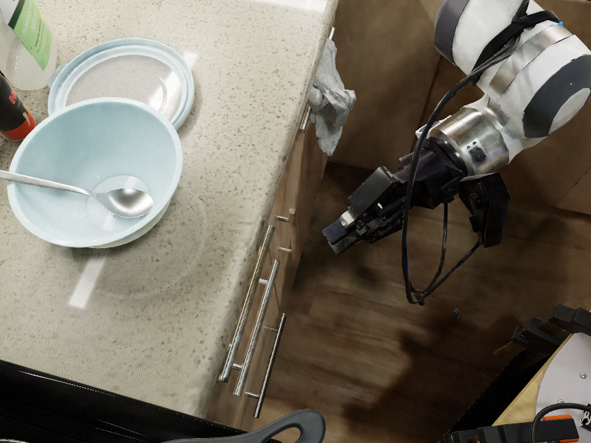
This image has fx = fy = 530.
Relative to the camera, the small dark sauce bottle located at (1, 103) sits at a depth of 23.6 inches.
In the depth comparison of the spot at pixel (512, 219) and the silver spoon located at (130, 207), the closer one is the silver spoon located at (130, 207).
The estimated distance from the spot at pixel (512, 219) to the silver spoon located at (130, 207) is 49.5 inches.
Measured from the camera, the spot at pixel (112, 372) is 20.9 inches away.
